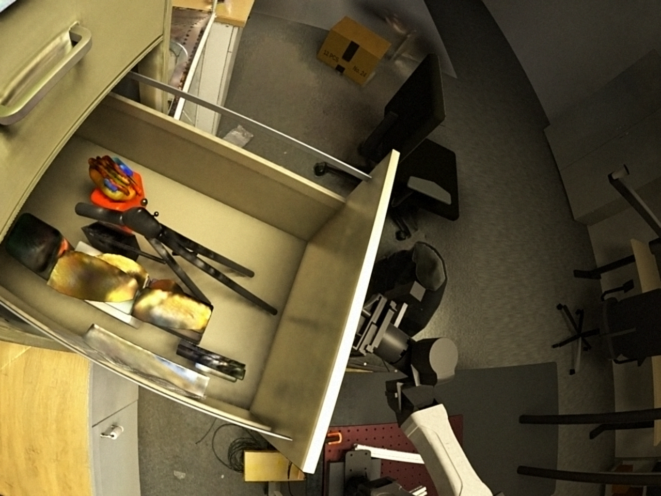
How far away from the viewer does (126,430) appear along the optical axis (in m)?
0.904

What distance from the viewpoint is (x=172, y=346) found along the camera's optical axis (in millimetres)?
486

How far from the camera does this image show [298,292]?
532mm

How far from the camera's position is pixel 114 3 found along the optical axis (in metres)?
0.196

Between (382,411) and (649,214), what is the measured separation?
0.827 meters

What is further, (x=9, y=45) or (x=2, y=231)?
(x=2, y=231)

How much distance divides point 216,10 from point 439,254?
4.272 ft

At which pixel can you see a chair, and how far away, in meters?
(421, 161), 1.658 meters

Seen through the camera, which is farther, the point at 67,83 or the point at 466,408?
the point at 466,408

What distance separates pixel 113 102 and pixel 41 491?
744 millimetres

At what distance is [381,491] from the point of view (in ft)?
1.858

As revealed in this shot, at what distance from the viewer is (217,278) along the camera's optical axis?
435mm

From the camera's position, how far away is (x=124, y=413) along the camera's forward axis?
0.896 metres

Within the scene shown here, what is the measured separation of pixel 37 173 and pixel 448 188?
170.5 centimetres

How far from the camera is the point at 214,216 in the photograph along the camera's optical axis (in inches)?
22.98

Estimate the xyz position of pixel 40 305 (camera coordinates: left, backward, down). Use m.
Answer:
(0.471, -0.413, 0.093)

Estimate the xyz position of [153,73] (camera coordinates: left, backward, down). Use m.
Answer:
(0.232, -0.370, -0.229)

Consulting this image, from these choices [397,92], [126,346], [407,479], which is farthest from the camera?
[397,92]

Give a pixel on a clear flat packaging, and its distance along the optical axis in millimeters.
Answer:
(152,368), 328 millimeters

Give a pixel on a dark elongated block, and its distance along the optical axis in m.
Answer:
[226,365], 0.406 m
